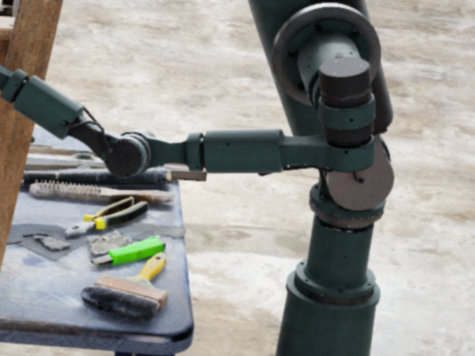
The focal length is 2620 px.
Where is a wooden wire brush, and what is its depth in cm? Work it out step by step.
Location: (50, 188)
Edge pixels: (29, 186), (173, 200)
Apparent span = sqrt((173 - 29)^2 + (200 - 186)^2) = 145 px
Real span: about 25.6 cm
Depth = focal length * real span / apparent span = 2620 * 25.6 / 145 = 462.6 cm
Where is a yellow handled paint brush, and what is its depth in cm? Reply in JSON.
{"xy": [120, 303], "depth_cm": 422.7}
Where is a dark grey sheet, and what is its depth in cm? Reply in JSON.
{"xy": [15, 233], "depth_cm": 447.3}
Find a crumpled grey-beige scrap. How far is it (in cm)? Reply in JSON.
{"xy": [102, 243], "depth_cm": 445.5}
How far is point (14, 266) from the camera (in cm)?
436.8
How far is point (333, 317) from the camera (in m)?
4.354
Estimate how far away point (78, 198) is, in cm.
461.1
